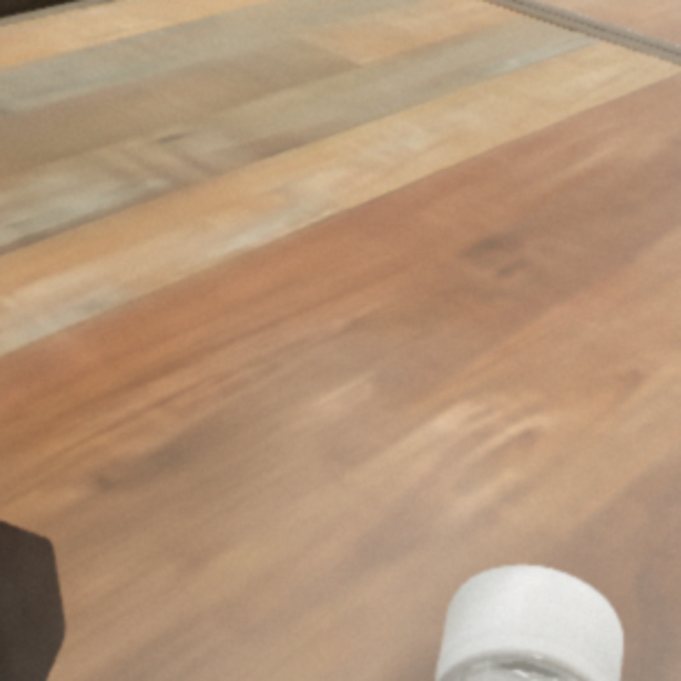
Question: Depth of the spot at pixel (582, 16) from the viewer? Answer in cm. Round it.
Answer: approximately 56 cm

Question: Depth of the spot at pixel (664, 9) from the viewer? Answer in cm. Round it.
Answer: approximately 57 cm

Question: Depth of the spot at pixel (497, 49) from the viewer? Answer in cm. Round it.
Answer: approximately 52 cm

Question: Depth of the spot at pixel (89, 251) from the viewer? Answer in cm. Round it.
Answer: approximately 36 cm

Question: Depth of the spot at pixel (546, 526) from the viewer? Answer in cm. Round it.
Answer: approximately 25 cm

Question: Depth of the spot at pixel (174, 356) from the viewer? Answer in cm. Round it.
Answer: approximately 31 cm

